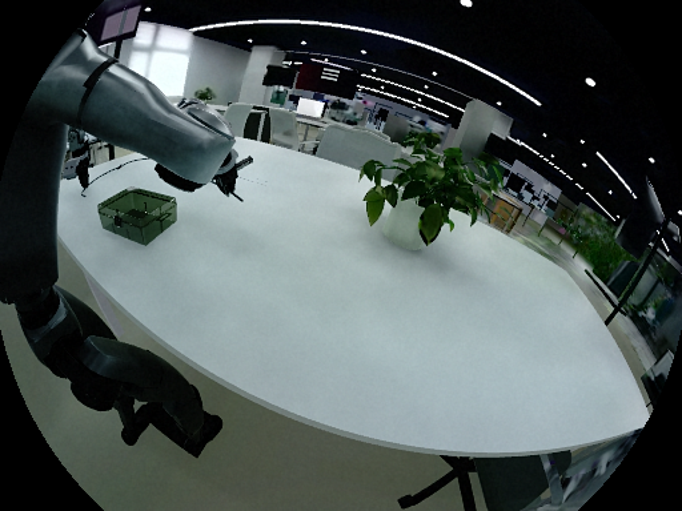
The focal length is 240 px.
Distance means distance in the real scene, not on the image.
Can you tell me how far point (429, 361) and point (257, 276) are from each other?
12.38 inches

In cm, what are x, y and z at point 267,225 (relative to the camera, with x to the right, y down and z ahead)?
(-16.9, -6.9, 52.9)

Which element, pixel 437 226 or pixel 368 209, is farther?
pixel 368 209

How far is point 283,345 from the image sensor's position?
0.975ft

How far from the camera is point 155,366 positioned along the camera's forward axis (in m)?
0.315

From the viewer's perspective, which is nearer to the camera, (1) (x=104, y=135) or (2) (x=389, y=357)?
(1) (x=104, y=135)

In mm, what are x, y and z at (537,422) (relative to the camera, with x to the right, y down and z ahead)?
(348, 296, 248)

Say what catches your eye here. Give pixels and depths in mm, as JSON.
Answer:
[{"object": "green potted plant", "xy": [409, 217], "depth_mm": 578}, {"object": "translucent green plastic box", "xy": [156, 210], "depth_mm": 355}]

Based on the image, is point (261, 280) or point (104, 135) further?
point (261, 280)

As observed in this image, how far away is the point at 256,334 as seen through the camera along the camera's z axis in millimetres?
298

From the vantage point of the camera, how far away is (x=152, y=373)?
30.2 centimetres

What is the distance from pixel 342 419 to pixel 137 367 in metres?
0.343

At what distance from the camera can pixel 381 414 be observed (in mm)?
248

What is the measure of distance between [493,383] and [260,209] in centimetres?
63.9

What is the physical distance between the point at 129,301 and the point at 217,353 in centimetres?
16.9

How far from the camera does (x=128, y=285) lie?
274 mm

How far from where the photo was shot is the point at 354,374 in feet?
0.949

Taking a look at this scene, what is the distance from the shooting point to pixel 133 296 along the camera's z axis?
26.5 centimetres
